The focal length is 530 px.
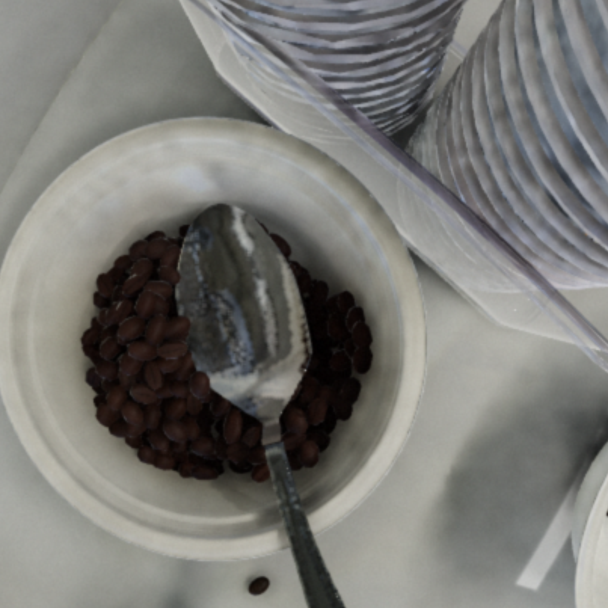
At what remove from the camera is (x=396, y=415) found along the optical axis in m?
0.169

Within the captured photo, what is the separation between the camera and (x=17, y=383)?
0.172 metres

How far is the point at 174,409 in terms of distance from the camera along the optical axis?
198mm

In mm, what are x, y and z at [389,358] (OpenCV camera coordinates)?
(29, 19, 178)

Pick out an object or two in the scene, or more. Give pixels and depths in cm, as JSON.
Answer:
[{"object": "silver spoon", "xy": [264, 347], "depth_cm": 20.6}]

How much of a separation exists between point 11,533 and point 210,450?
13.4 cm

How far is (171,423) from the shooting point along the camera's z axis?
19.5cm

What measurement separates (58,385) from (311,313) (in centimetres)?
10.5

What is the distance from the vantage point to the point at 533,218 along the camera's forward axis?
4.29 inches

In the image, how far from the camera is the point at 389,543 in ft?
0.731

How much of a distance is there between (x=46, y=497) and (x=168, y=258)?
0.449 ft

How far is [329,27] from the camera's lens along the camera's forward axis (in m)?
0.111

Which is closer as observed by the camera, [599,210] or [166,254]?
[599,210]

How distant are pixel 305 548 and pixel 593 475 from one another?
13.0cm

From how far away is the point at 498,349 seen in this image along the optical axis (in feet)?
0.732

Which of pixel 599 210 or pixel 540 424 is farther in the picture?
pixel 540 424

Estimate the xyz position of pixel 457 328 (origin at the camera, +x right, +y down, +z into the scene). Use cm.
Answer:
(6.7, 1.1, 22.4)
